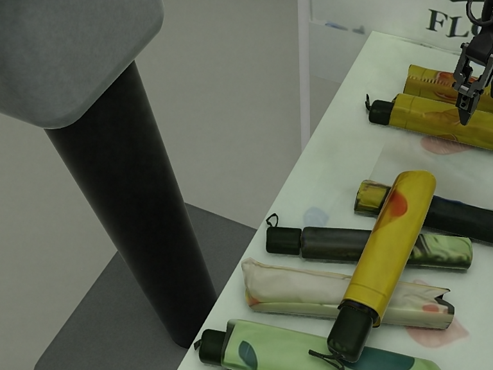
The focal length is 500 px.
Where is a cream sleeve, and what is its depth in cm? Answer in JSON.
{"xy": [319, 293], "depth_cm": 58.8}
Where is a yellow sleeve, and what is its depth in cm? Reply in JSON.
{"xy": [411, 194], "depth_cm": 61.0}
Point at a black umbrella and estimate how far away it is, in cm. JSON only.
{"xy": [323, 239], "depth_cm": 64.6}
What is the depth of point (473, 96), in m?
0.563
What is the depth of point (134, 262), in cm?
79.7
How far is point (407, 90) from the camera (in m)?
0.819
